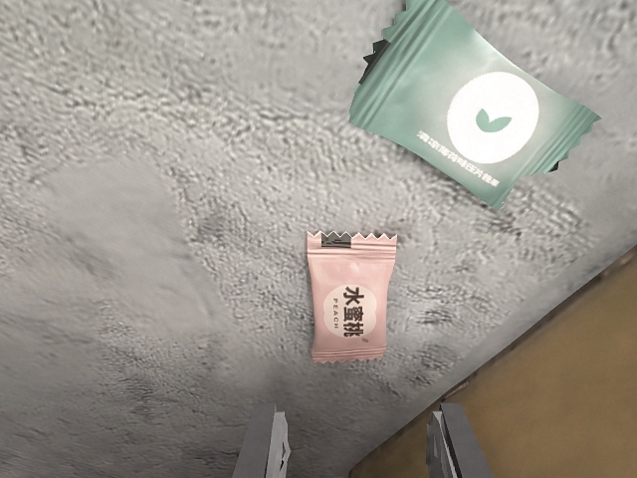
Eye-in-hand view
the surface at column 629, row 23 z distance from camera (cm):
7.2
which nearer the green candy packet at column 456, row 118 vs the pink small snack packet at column 351, row 312:
green candy packet
shallower of the surface at column 596, row 216 and the surface at column 331, row 441:
surface at column 596, row 216
the surface at column 240, row 268-the surface at column 482, row 112 closer to camera:
surface at column 482, row 112
distance from camera to the surface at column 354, row 98 (cm):
8.3
camera depth of the surface at column 185, row 75 (cm):
8.2
measured distance the surface at column 331, row 441 to the surface at column 596, row 216 (cm):
12.6
point-to-point distance the green candy packet at column 456, row 118–the surface at column 354, row 98 (cm):
2.1
